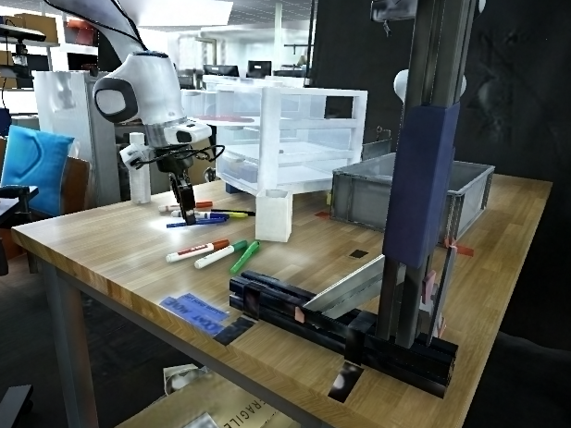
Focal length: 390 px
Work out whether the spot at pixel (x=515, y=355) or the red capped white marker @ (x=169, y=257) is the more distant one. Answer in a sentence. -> Between the spot at pixel (x=515, y=355) and the red capped white marker @ (x=169, y=257), the object deeper in the scene is the spot at pixel (x=515, y=355).
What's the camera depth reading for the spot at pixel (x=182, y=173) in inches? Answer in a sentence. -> The spot at pixel (x=182, y=173) has a depth from the camera of 31.9 inches.
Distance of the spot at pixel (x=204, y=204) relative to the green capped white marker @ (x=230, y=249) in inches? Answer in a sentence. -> The green capped white marker @ (x=230, y=249) and the spot at pixel (x=204, y=204) are 11.9 inches apart.
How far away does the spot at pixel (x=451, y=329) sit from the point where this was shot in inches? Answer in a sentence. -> The image puts the spot at pixel (x=451, y=329) at a depth of 21.3 inches.
